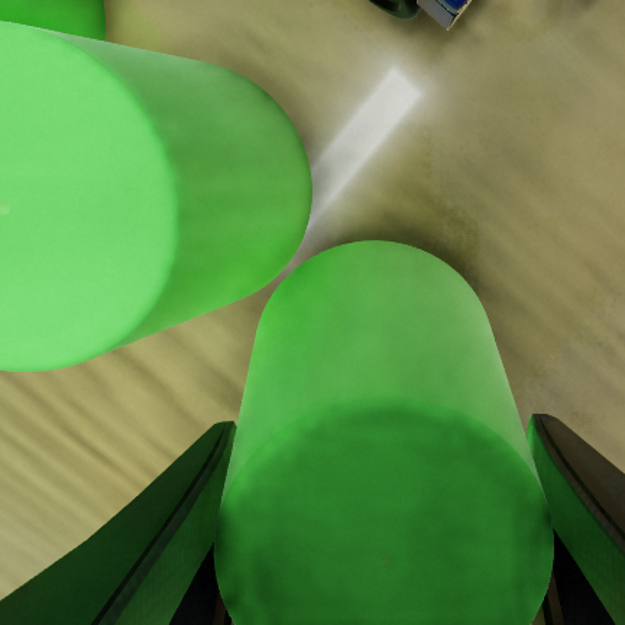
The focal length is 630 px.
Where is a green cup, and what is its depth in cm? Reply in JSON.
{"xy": [368, 388], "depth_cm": 7.7}
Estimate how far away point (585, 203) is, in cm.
16.2
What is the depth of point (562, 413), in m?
0.174
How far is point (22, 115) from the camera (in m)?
0.074
